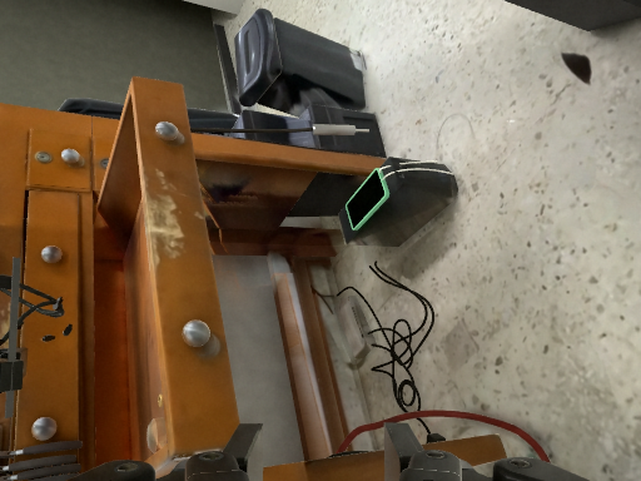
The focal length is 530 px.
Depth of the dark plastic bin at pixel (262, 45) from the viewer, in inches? Around 51.1 inches.
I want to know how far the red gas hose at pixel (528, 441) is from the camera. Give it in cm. It's about 98.1 centimetres away.
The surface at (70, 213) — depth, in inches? 35.4 inches or so.
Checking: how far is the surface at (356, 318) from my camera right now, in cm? Approximately 149.7 centimetres.
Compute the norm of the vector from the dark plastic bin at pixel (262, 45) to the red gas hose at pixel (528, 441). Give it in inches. approx 41.6 inches
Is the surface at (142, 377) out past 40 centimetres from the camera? Yep
